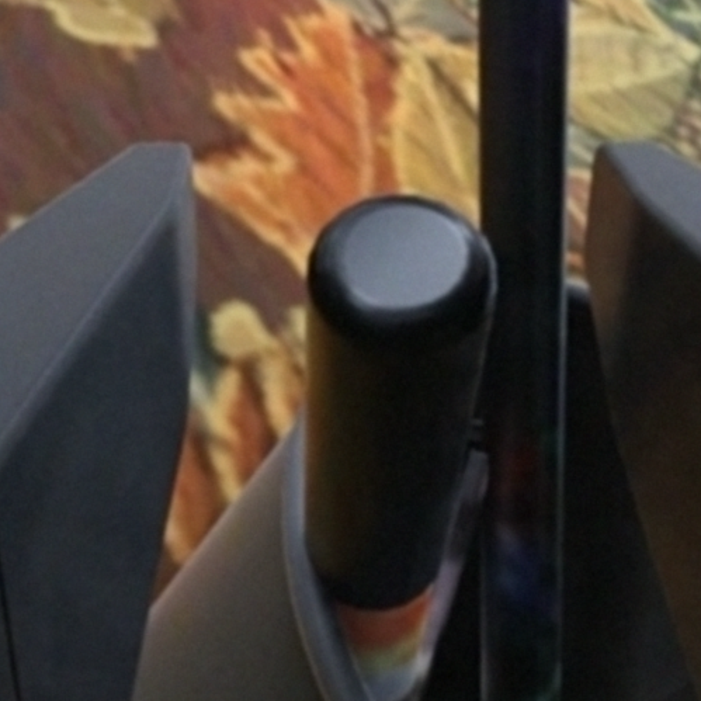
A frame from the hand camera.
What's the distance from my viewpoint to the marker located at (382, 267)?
100mm
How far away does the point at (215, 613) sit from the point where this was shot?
159mm
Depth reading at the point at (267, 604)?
147mm
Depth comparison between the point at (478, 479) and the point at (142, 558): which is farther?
the point at (478, 479)
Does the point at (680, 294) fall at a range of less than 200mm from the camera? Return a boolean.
true
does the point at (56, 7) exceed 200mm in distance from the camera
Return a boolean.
true
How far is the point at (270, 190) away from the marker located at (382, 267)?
189mm
